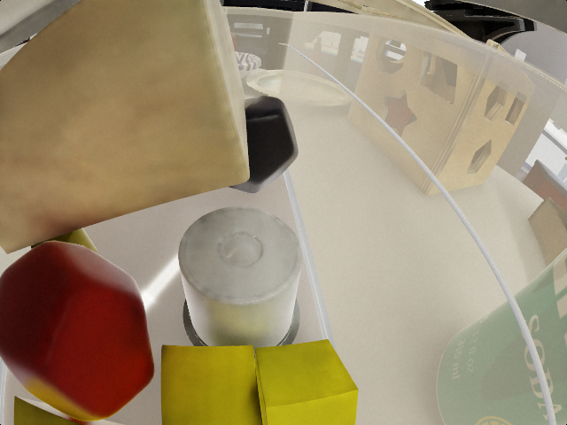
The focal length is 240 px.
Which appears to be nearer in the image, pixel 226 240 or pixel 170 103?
pixel 170 103

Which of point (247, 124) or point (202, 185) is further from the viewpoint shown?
point (247, 124)

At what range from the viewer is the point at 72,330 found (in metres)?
0.037

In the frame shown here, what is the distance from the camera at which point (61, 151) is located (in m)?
0.047

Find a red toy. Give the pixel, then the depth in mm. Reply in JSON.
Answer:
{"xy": [99, 367], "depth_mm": 40}

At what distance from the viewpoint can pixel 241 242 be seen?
0.071m

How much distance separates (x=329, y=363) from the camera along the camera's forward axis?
0.062m

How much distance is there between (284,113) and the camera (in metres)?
0.126

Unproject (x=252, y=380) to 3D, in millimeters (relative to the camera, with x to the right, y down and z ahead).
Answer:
(-9, 48, 58)

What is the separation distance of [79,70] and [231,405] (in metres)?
0.094

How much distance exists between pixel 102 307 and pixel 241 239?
0.045 meters

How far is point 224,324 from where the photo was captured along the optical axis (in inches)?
2.48

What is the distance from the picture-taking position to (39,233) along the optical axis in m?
0.060

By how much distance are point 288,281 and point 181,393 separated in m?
0.046

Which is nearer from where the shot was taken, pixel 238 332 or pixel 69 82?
pixel 69 82

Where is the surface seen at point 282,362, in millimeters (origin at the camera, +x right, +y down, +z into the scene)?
(0, 44, 63)

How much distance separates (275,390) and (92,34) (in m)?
0.097

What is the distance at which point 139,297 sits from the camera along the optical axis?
2.44 inches
